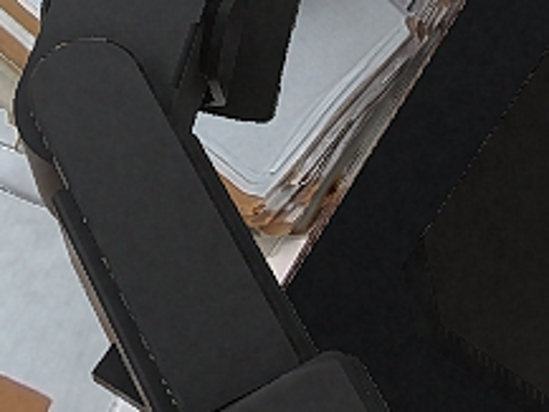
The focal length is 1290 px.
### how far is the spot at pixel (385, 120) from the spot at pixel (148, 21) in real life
14.6 in

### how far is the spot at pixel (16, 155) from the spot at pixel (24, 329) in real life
4.4 in

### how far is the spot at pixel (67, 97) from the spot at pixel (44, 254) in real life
14.6 in

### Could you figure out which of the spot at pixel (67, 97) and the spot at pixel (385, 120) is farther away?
the spot at pixel (385, 120)

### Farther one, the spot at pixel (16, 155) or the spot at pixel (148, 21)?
the spot at pixel (16, 155)

